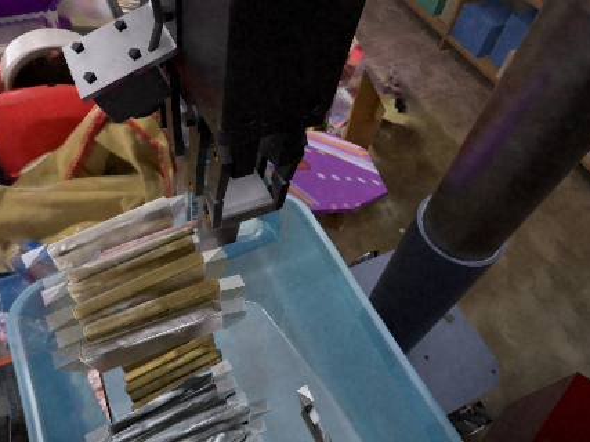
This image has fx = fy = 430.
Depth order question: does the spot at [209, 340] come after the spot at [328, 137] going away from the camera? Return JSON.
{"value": false}
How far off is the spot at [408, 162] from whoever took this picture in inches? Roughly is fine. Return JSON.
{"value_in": 79}
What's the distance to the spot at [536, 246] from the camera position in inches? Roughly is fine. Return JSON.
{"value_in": 71}
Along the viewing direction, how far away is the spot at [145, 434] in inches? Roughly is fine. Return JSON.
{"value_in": 10}
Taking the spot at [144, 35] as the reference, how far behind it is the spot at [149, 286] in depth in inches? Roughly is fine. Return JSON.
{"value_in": 3}
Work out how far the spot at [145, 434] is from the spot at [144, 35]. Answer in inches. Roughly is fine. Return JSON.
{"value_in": 9}
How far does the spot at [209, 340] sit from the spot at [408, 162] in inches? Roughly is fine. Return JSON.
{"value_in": 72}
